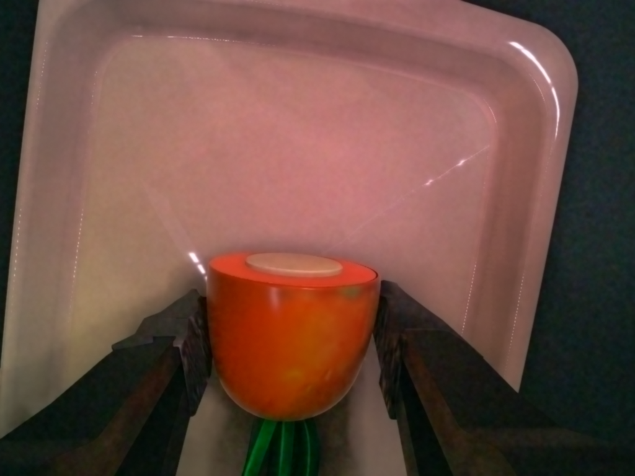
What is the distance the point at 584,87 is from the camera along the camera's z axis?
0.445ft

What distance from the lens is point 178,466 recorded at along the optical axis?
14.5cm

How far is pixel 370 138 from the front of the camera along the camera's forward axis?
0.134 meters

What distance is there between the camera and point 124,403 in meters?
0.076

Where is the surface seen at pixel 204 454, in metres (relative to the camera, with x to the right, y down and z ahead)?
(-0.036, 0.070, 0.145)

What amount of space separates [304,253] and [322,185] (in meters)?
0.021

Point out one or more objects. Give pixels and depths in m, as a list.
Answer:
- orange toy carrot [305, 320]: 0.093 m

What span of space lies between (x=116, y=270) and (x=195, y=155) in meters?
0.043

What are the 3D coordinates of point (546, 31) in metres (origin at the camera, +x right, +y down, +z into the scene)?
(0.062, -0.056, 0.122)

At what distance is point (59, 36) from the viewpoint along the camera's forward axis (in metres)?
0.123

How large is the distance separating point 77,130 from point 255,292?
0.083 metres

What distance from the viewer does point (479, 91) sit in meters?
0.133

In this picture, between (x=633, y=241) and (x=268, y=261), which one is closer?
(x=268, y=261)

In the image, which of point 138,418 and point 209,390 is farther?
point 209,390

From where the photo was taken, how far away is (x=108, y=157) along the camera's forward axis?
13.5cm

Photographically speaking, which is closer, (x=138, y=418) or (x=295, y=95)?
(x=138, y=418)

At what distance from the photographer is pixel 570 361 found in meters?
0.145

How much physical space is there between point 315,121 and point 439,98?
0.124ft
